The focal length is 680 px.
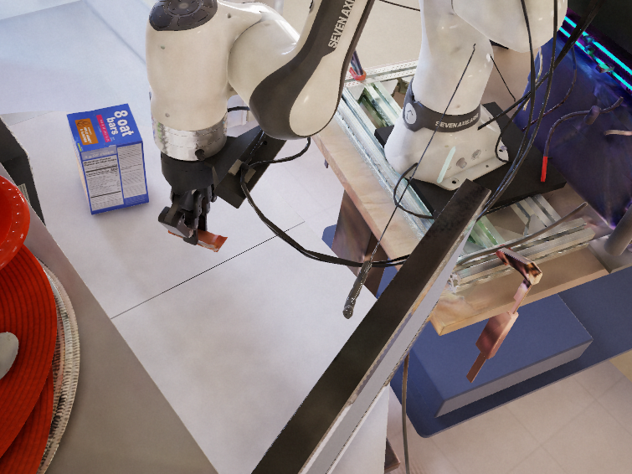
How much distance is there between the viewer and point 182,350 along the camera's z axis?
0.954 m

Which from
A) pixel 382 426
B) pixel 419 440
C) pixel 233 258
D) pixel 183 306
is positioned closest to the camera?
pixel 382 426

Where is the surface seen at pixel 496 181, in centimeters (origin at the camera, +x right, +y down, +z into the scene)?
(31.0, -9.6, 117.0)

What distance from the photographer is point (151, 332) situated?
967 millimetres

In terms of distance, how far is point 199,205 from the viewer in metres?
0.891

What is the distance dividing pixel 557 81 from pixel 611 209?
0.811ft

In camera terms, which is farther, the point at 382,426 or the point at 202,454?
the point at 382,426

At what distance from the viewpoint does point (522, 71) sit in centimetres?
147.7

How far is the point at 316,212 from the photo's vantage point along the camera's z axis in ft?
6.994

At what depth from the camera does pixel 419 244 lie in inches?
29.10

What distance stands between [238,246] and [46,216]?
0.307 m

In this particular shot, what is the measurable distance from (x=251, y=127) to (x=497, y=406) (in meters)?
1.247

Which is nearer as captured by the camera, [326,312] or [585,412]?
[326,312]

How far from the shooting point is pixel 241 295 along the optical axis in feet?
3.366

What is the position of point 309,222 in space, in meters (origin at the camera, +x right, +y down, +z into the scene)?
(-0.021, -0.045, 2.101)

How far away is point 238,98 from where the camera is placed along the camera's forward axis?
7.376 ft

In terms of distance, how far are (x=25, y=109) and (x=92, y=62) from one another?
0.325 m
